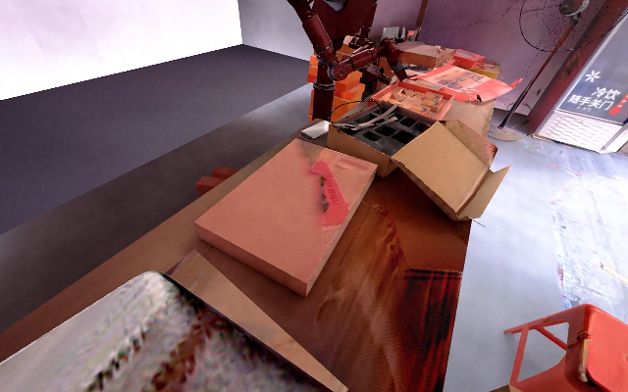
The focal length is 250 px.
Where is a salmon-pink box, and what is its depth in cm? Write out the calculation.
Pixel: (308, 181)
Endpoints: (247, 177), (343, 232)
Apparent span = sqrt((343 - 247)^2 + (232 - 177)^2) = 111 px
Real span: about 31.2 cm
Distance = focal length * real span / apparent span = 250 * 31.2 / 111 = 70.3 cm
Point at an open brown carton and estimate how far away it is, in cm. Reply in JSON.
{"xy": [453, 147], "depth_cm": 93.5}
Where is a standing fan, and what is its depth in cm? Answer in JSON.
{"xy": [494, 131], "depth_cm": 270.4}
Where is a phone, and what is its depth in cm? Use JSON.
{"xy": [311, 133], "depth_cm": 103.1}
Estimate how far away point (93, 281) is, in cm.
53.8
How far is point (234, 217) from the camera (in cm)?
61.5
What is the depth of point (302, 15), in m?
1.02
